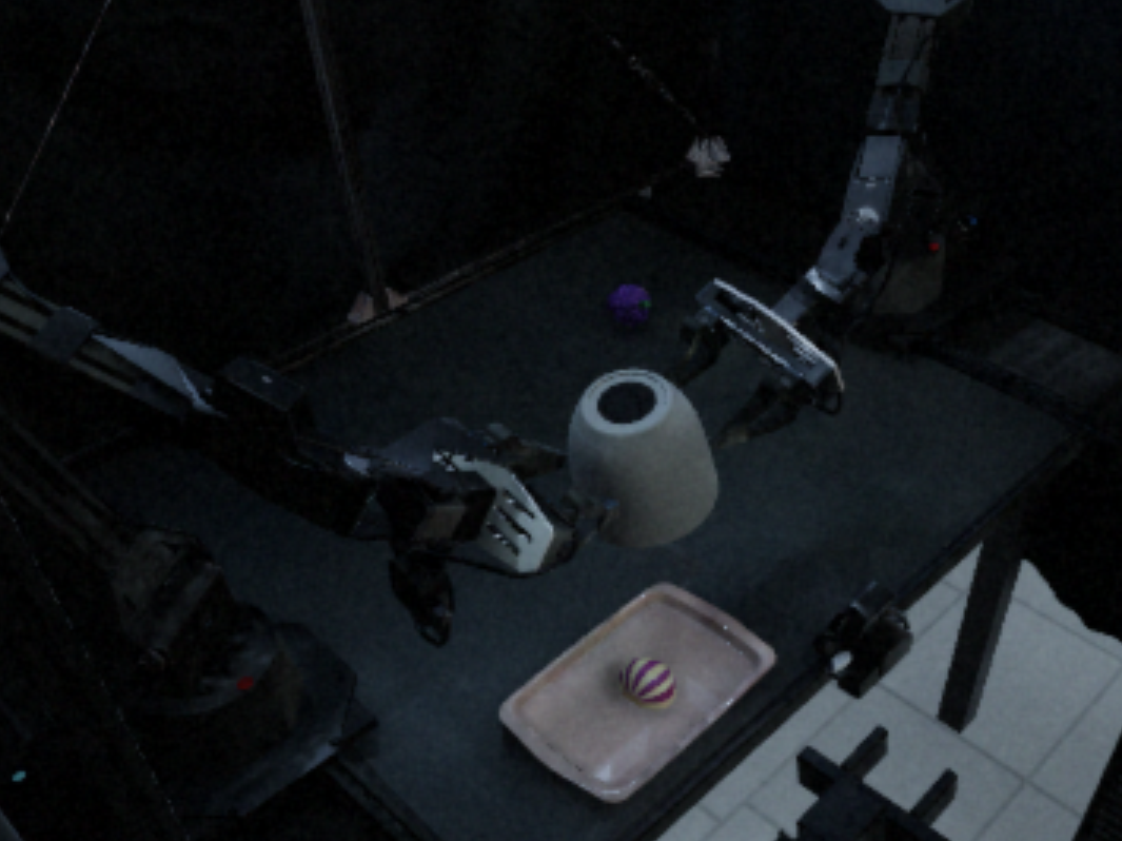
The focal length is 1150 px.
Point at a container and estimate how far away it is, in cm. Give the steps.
Position in the image: (633, 431)
Edges: (610, 373), (666, 543)
Size in pixels = √((666 − 610)² + (543 − 373)²) = 179 px
Actual size ≈ 14.7 cm
Distance = focal length × actual size ÷ size in pixels = 1150 × 14.7 ÷ 179 = 94.4 cm
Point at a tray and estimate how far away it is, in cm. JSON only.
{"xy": [570, 744], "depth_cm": 98.1}
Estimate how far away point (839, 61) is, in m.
1.522
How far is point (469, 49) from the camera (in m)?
1.358
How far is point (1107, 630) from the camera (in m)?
1.762
